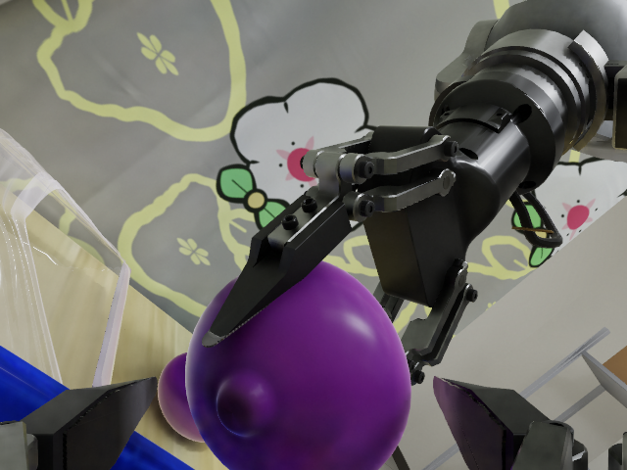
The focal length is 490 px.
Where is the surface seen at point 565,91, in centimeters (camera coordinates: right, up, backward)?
(13.1, 7.4, -25.2)

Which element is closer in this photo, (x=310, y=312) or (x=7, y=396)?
(x=310, y=312)

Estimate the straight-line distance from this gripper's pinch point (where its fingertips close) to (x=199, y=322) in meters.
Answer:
0.038

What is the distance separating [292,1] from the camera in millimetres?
491

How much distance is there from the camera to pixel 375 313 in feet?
0.504

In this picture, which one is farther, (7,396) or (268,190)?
(268,190)

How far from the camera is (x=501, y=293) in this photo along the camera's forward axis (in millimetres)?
706

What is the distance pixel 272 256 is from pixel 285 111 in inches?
16.03

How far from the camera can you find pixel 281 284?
0.483 feet

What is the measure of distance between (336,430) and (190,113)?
43.8 centimetres

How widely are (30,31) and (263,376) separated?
0.456 m

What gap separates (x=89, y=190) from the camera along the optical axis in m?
0.515

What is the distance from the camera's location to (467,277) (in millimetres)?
686

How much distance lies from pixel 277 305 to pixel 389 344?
0.037m

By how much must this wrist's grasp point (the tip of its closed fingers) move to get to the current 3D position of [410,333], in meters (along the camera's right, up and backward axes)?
(0.049, 0.005, -0.053)

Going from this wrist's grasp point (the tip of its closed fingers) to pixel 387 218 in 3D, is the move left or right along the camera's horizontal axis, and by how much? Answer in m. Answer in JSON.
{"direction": "right", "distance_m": 0.035}

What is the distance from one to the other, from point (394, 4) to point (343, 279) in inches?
17.88

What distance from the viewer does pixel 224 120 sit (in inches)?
20.65

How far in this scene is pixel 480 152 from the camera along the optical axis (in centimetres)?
21.6

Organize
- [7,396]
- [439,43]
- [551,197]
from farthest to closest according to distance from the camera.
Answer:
[551,197]
[439,43]
[7,396]

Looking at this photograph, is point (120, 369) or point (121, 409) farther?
point (120, 369)

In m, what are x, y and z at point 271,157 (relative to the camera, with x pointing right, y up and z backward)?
(-0.048, 0.089, -0.558)

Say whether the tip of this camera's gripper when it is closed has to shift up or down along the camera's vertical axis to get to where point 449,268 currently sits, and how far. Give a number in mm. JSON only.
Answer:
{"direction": "up", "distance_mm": 32}

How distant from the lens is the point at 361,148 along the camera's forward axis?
198 mm

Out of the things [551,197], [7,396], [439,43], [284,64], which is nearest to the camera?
[7,396]

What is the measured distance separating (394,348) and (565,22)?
9.28 inches

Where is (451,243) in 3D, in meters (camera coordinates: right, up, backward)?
(0.062, -0.004, -0.219)
